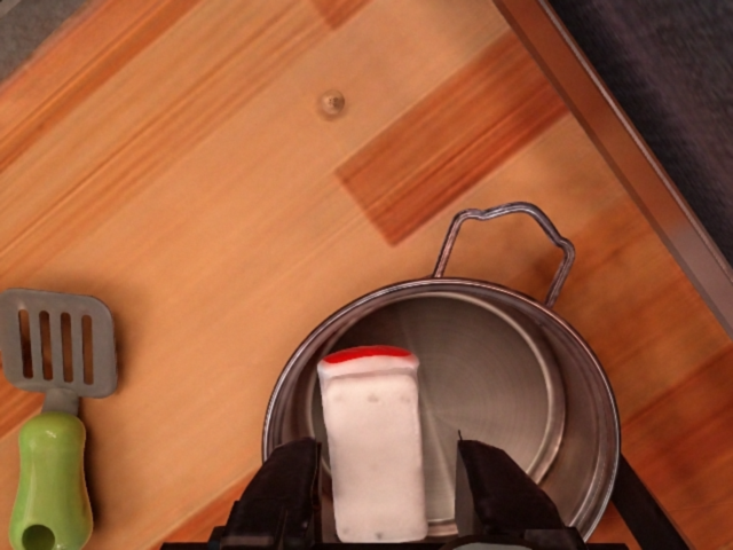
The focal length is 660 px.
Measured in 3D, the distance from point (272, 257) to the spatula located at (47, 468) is 9.2 centimeters.
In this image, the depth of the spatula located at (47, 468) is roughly 19.7 centimeters.
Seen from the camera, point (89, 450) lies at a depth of 21.4 centimeters.
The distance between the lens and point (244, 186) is 19.8 centimeters.
